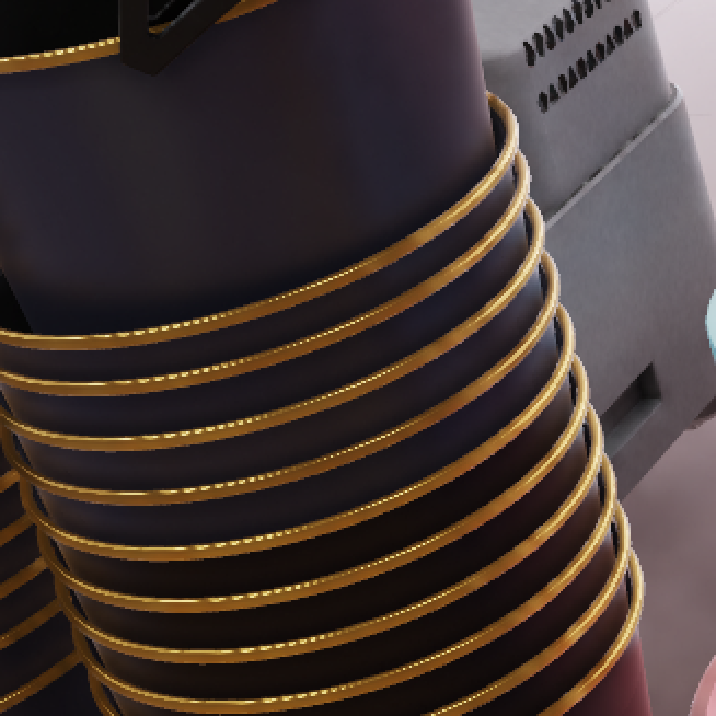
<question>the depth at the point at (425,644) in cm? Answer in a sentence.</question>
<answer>I'd say 115.2 centimetres.</answer>
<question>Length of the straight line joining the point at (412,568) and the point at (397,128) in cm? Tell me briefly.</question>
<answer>roughly 17.6 centimetres</answer>
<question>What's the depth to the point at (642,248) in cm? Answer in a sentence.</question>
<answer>The depth is 176.2 centimetres.</answer>
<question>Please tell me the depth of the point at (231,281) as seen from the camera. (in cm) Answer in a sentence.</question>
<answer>It's 109.1 centimetres away.</answer>
